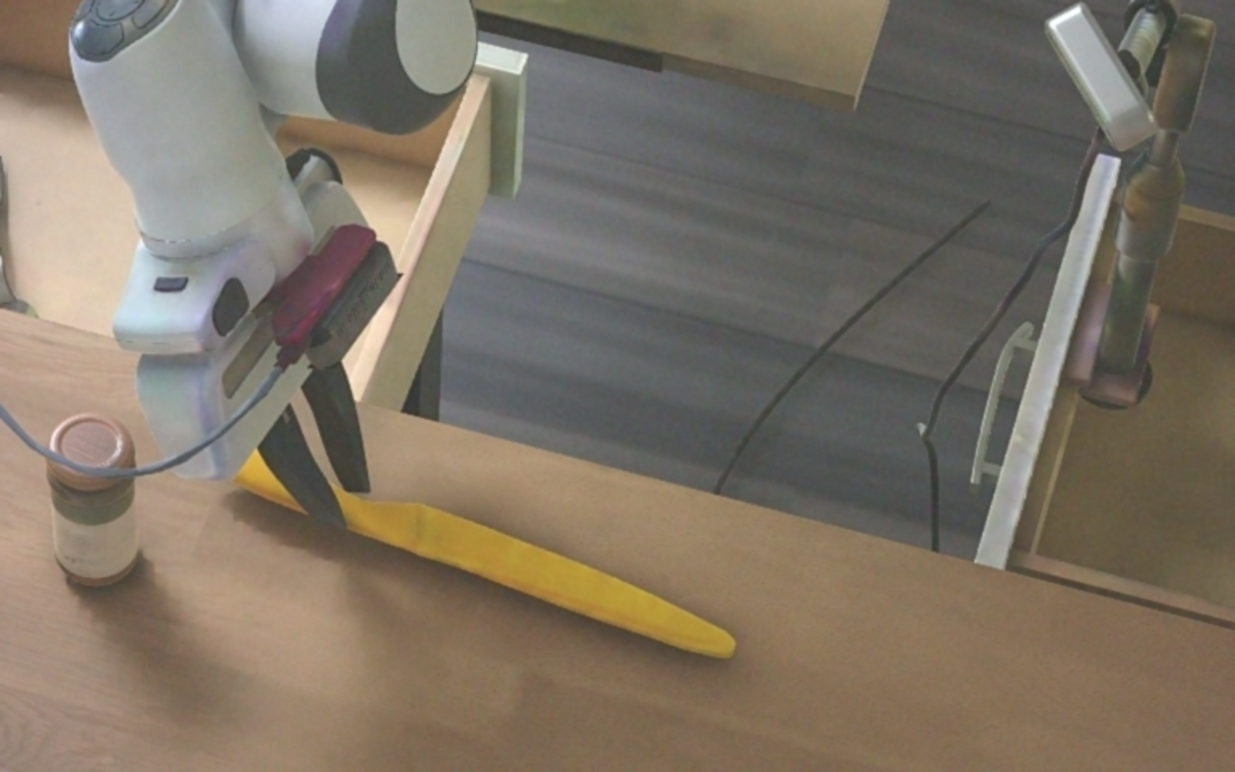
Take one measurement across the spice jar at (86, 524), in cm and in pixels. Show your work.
Actual span: about 4.7 cm
Edge pixels: (53, 527), (136, 522)
Span in pixels = sqrt((136 - 53)^2 + (527 - 522)^2) = 83 px
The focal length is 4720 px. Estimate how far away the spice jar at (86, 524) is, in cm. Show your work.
Depth = focal length * actual span / span in pixels = 4720 * 4.7 / 83 = 267.3 cm
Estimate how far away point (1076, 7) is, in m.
2.507
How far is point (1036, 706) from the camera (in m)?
2.684
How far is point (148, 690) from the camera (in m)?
2.659
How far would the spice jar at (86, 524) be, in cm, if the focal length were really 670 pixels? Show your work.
Depth = focal length * actual span / span in pixels = 670 * 4.7 / 83 = 37.9 cm
